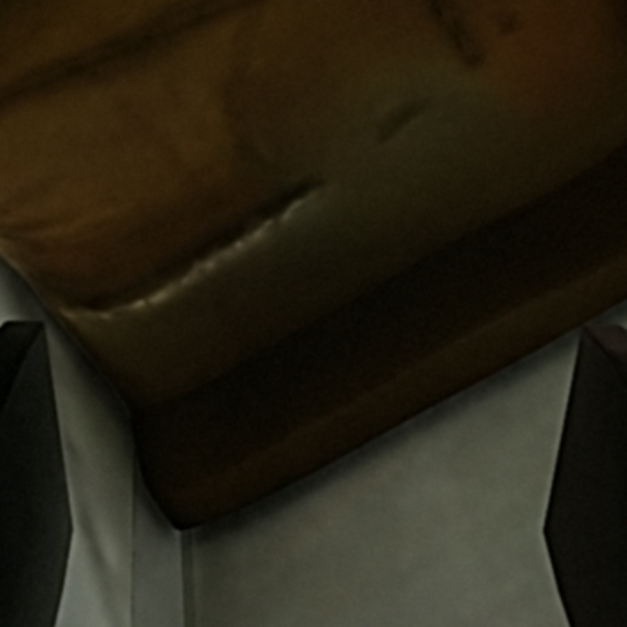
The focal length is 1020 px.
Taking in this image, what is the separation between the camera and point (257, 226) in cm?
21.8

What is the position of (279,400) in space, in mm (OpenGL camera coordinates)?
(-8, -20, -230)

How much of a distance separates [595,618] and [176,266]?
0.15 meters

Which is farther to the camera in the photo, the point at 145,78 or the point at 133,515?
the point at 133,515

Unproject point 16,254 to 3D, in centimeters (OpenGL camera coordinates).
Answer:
(-6.3, 1.2, -21.3)

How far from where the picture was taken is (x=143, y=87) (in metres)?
0.19

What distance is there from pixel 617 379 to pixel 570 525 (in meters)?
0.02

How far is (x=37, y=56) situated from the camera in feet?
0.57

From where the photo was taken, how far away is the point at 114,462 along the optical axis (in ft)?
0.75

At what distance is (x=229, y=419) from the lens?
0.765 feet

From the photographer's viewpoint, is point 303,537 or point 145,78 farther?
point 303,537

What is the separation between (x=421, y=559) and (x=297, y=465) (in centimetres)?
4.3

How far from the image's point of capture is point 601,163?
231 millimetres

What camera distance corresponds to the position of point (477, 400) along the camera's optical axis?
0.23 m

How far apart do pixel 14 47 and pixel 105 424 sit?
9.6 cm

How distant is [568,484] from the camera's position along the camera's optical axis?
0.10 meters

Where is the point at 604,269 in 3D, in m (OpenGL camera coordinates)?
(0.061, 0.009, -0.217)

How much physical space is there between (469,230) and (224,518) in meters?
0.09

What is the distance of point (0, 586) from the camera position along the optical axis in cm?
7.2

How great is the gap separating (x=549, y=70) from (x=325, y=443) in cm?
9.2
